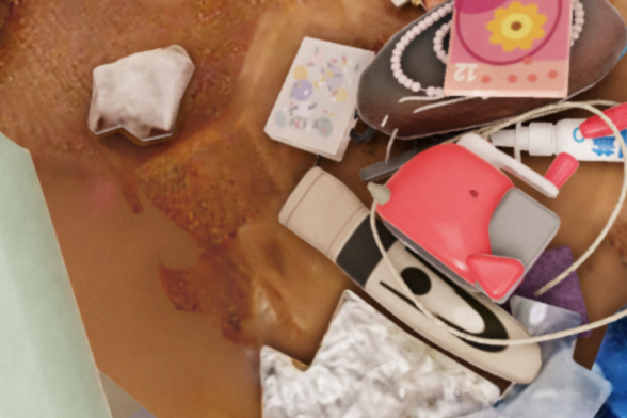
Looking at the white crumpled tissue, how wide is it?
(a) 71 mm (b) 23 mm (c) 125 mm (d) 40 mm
a

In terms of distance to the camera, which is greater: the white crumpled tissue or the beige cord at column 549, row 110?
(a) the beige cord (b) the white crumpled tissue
b

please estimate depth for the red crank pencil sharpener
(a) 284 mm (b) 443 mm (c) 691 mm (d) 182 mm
b

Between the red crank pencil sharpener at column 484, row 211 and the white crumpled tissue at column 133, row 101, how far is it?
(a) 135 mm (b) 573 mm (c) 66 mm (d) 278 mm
d

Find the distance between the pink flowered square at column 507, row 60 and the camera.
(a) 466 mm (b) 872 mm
a

